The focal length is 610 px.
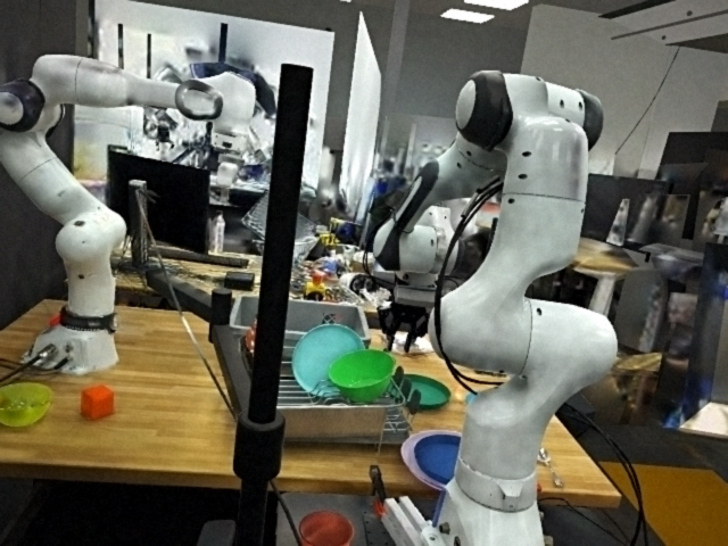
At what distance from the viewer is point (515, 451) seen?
2.731 feet

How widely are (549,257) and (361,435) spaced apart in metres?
0.676

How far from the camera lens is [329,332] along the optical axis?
1.476m

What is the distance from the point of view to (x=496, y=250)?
0.820 meters

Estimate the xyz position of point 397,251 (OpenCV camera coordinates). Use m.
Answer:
(0.064, -0.040, 1.163)

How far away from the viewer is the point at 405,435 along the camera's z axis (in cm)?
137.9

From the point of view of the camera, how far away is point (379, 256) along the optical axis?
3.880ft

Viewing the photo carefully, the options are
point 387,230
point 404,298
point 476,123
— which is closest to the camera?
point 476,123

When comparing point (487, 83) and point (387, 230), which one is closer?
point (487, 83)

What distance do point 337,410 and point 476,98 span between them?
2.327 feet

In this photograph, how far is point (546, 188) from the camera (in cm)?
77.7

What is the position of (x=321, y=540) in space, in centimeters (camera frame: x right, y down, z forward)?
(-6.5, 40.6, 91.8)

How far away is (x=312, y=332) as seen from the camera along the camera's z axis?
146.4 centimetres

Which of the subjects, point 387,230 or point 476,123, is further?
point 387,230

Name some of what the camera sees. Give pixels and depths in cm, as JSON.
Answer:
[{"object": "orange block", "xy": [91, 399], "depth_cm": 130.1}, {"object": "green bowl", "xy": [370, 380], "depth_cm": 147.8}, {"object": "light blue plate", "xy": [315, 366], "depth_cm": 148.1}, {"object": "yellow-green bowl", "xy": [17, 396], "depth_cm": 130.9}]

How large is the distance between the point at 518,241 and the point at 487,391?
0.768ft

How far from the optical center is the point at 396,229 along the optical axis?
3.737 ft

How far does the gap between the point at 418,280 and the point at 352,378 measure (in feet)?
1.096
